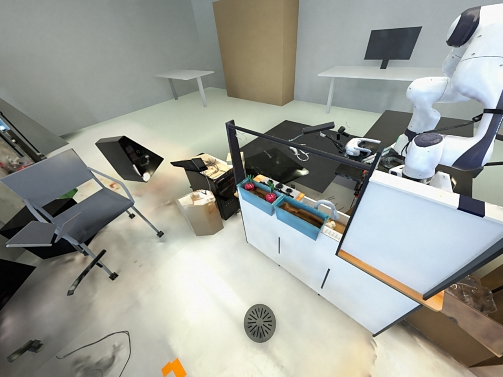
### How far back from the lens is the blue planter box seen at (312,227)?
approx. 85.0 cm

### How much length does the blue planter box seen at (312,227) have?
approx. 26.7 cm

